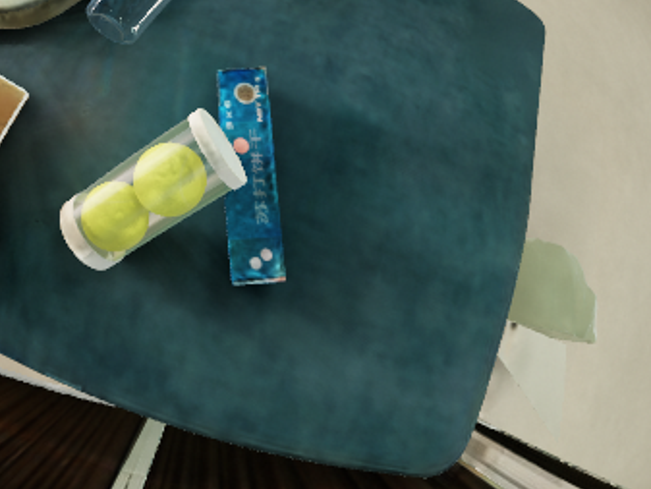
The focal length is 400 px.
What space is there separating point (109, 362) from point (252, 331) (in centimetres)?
15.0

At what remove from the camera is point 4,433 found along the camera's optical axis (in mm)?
529

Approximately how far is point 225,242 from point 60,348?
206 millimetres

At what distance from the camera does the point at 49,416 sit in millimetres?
677

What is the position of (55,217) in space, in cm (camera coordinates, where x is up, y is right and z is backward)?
(2.5, -27.3, -34.4)

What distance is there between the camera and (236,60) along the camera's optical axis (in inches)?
15.89

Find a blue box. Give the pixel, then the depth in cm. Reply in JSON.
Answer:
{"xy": [248, 236], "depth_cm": 35.1}

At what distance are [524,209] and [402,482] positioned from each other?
41.8cm

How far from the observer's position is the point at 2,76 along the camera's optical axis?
329 mm

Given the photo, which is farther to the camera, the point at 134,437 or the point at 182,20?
the point at 134,437

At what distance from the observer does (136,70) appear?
0.374 m

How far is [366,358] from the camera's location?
42.0cm

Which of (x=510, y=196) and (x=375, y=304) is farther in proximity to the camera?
(x=510, y=196)

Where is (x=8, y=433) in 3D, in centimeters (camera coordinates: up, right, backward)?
(-37.5, -58.4, -53.7)

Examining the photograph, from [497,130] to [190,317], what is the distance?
43.8cm

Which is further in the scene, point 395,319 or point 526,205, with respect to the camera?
point 526,205

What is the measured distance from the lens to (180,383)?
1.209 ft

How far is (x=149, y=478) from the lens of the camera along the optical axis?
57.2 cm
